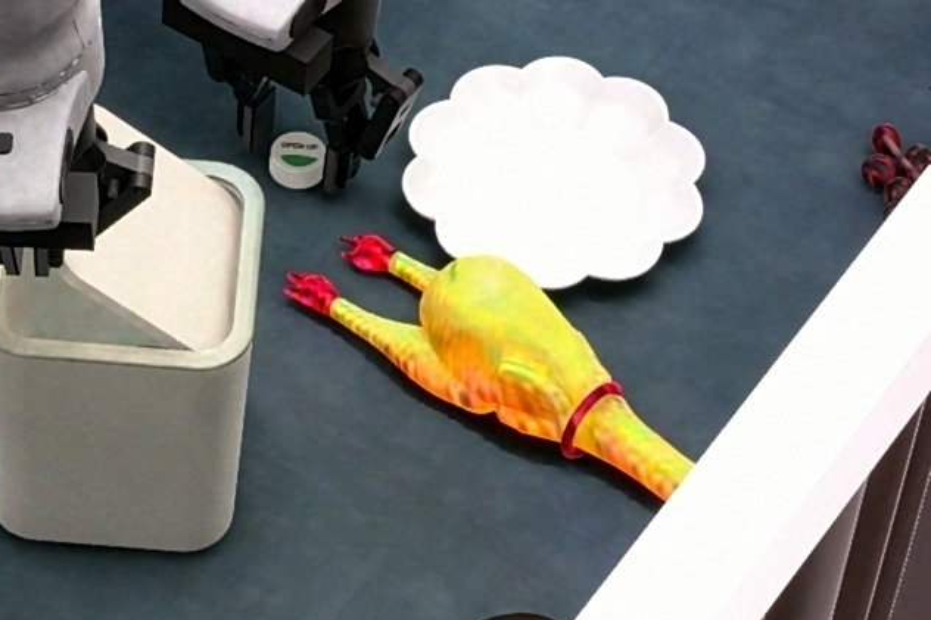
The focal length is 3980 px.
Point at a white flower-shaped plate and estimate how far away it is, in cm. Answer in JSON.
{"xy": [622, 187], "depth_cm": 224.2}
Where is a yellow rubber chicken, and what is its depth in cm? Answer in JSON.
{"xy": [503, 364], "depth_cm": 209.7}
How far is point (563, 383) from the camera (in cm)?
209.4
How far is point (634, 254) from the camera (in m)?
2.20
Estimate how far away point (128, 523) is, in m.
2.06
